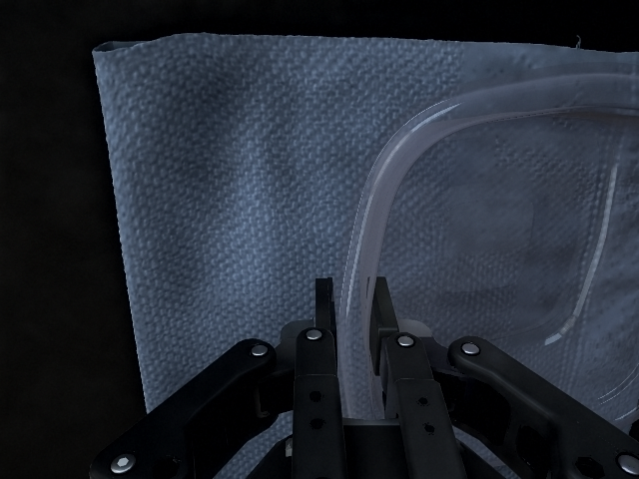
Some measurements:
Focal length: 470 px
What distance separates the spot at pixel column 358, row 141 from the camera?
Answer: About 0.239m from the camera.
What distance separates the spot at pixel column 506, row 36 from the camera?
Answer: About 0.244m from the camera.
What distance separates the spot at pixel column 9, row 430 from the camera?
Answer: About 0.264m from the camera.
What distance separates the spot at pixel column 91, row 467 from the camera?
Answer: About 0.107m from the camera.
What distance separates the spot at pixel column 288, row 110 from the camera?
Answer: About 0.226m from the camera.
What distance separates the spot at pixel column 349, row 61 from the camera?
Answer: About 0.225m from the camera.
